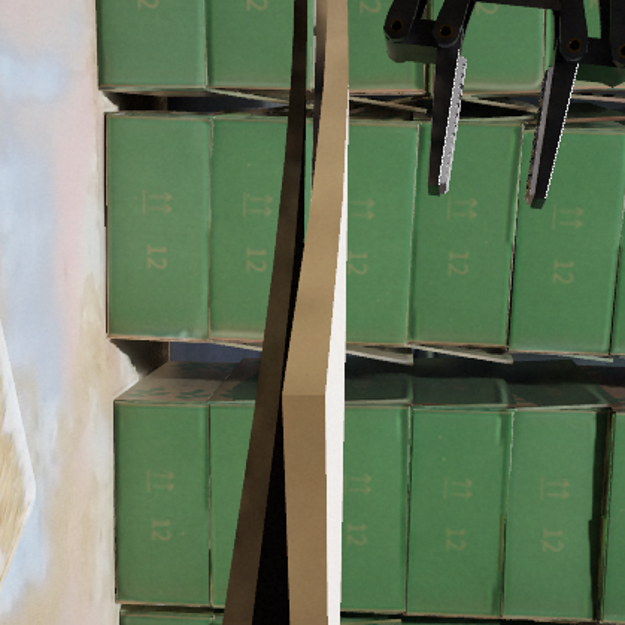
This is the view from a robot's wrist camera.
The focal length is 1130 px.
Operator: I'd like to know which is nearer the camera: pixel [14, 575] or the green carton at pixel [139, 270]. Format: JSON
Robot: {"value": "pixel [14, 575]"}
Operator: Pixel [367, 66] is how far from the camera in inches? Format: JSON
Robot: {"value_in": 36.6}
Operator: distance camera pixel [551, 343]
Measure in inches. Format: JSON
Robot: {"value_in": 38.6}
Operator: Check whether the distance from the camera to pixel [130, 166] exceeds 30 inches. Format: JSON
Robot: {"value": true}
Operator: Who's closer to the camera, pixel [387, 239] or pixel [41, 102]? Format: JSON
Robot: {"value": "pixel [41, 102]"}
